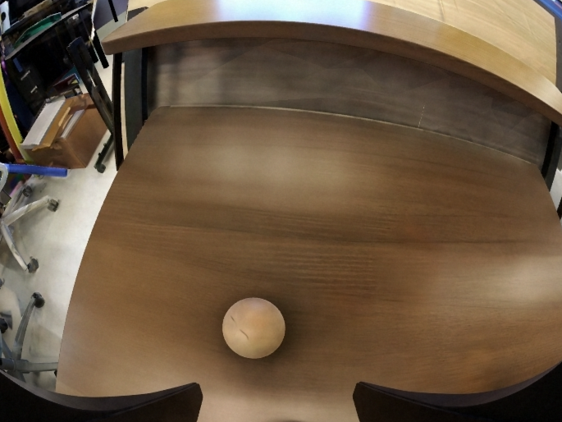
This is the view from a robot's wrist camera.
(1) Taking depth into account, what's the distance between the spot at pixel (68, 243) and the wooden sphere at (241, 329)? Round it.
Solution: approx 1.26 m
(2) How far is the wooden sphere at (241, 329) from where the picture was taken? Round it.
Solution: Depth: 0.14 m.
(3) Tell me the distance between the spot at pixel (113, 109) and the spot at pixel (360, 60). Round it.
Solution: My estimate is 0.29 m.
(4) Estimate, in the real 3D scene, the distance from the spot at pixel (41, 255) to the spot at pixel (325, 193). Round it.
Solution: It's about 1.42 m.
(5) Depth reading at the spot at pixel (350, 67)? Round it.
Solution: 0.27 m, roughly.
